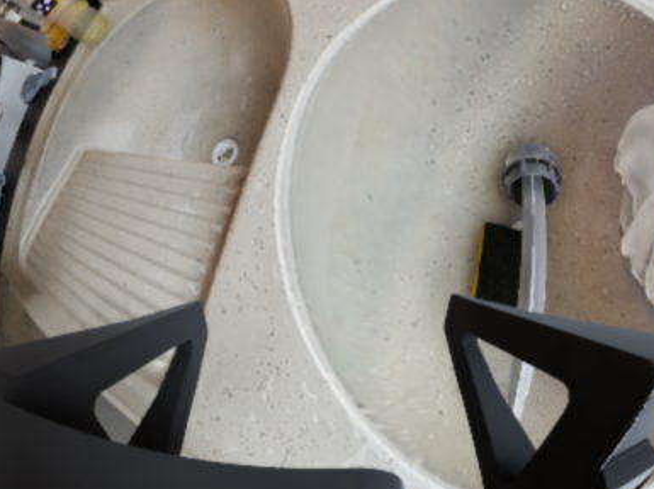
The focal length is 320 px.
The black ledge at <16, 153> lies at roughly 42.2cm from the camera.
The difference in camera distance, the spot at pixel <376, 277> minus the spot at pixel <503, 442>, is 25.5cm.
Comparing how far the spot at pixel <248, 104> and the long light-grey rod at <534, 192> are from the camera, the nearer is the long light-grey rod at <534, 192>.
In camera coordinates, the clear bottle at <72, 12> has a depth of 30.9cm.
In this photo, of the spot at pixel <411, 264> and the spot at pixel <349, 323>, the one closer to the camera is the spot at pixel <349, 323>.
The distance between the lens and the spot at pixel <571, 177> is 34.8cm.
The segment joining the black ledge at <16, 153> and the clear bottle at <72, 12> has a length of 31.3cm.
In this image, the depth of the spot at pixel <77, 297> is roughly 31.0cm.
